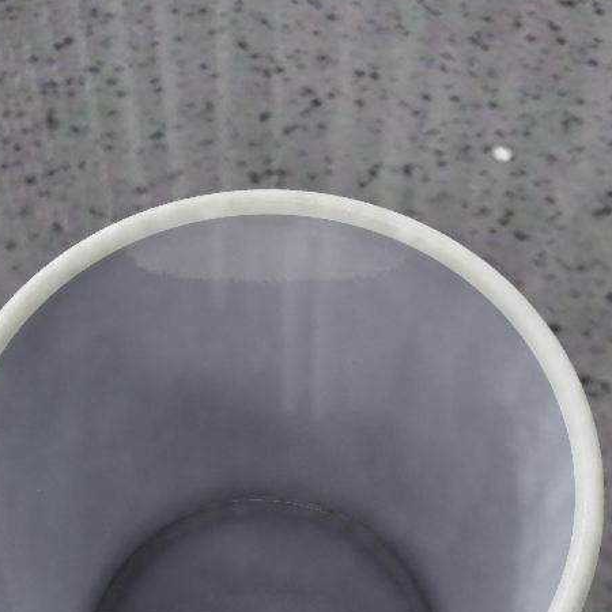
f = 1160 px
(1) What distance separates the white cup near <180, 541> from the camera?
Solution: 23.1 centimetres
(2) How far from the camera would you say the spot at pixel <437, 336> is?
Solution: 17.4 centimetres
(3) Order the spot at pixel <339, 36> and the spot at pixel <23, 321> by distance to the camera: which is closest?
Solution: The spot at pixel <23, 321>
(4) Guess how far the spot at pixel <22, 340> is from the lens.
Solution: 15.5 centimetres
(5) Depth reading at the spot at pixel <327, 274>?
Solution: 17.5 centimetres
(6) how far apart the white cup near <180, 541> and the spot at pixel <22, 340>
Solution: 8.8 centimetres
(7) Given the spot at pixel <4, 131> and the spot at pixel <528, 580>, return the one farther from the camera.
Solution: The spot at pixel <4, 131>
(8) How far is the spot at pixel <327, 274> away from the spot at pixel <437, 336>?
Solution: 1.9 centimetres
